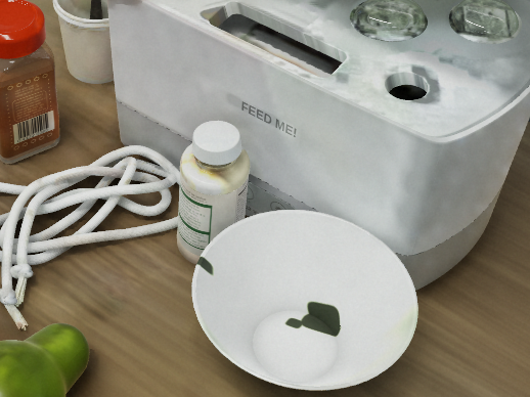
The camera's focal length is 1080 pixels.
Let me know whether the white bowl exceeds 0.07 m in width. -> yes
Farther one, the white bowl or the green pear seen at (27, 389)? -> white bowl
